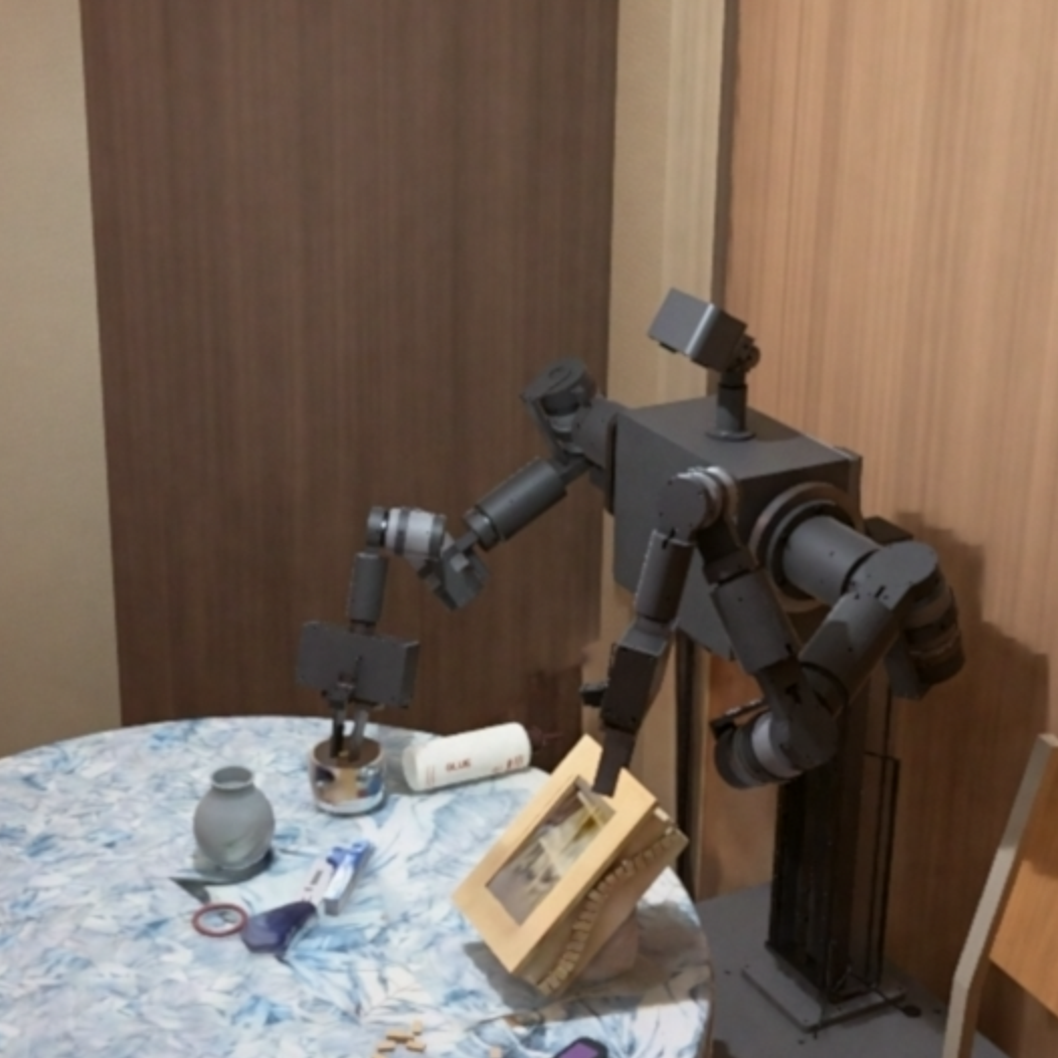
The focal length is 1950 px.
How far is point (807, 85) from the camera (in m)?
2.951
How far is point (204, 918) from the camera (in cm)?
236.7
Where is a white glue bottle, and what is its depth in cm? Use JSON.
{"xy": [433, 765], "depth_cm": 263.6}
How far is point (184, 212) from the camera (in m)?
3.034
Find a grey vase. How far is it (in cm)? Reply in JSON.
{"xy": [228, 827], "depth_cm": 242.2}
